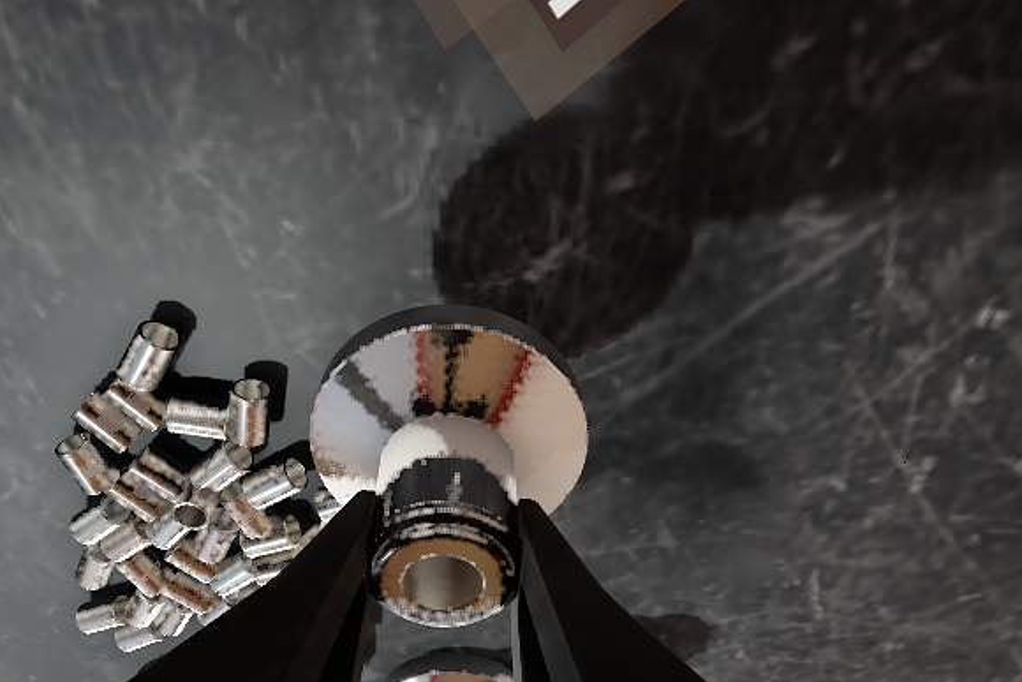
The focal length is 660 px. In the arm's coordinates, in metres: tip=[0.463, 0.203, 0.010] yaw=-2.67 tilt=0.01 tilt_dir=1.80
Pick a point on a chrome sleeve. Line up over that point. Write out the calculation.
Chrome sleeve: at (215, 466)
Spot straight below the gripper: (456, 342)
Error right in the picture: about -0.066 m
Error up in the picture: about -0.038 m
Picture right, in the arm's axes = (cos(yaw), sin(yaw)) = (cos(-2.67), sin(-2.67)) = (-0.891, -0.454)
Picture up, in the arm's axes = (-sin(yaw), cos(yaw)) = (0.454, -0.891)
Move = error right * picture right + error up * picture up = -0.066 * (-0.891, -0.454) + (-0.038) * (0.454, -0.891) = (0.042, 0.064) m
Target = tip + move = (0.463, 0.203) + (0.042, 0.064) = (0.505, 0.267) m
Length of the move = sqrt(0.042^2 + 0.064^2) = 0.077 m
Lined up already (within 0.02 m)? 0.077 >= 0.02, so no
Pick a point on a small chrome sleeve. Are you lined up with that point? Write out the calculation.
Small chrome sleeve: at (143, 370)
Spot straight below the gripper: (456, 342)
Error right in the picture: about -0.080 m
Error up in the picture: about -0.007 m
Picture right, in the arm's axes = (cos(yaw), sin(yaw)) = (cos(-2.67), sin(-2.67)) = (-0.891, -0.454)
Picture up, in the arm's axes = (-sin(yaw), cos(yaw)) = (0.454, -0.891)
Move = error right * picture right + error up * picture up = -0.080 * (-0.891, -0.454) + (-0.007) * (0.454, -0.891) = (0.068, 0.043) m
Target = tip + move = (0.463, 0.203) + (0.068, 0.043) = (0.531, 0.246) m
Length of the move = sqrt(0.068^2 + 0.043^2) = 0.080 m
Lined up (within 0.02 m)? 0.080 >= 0.02, so no
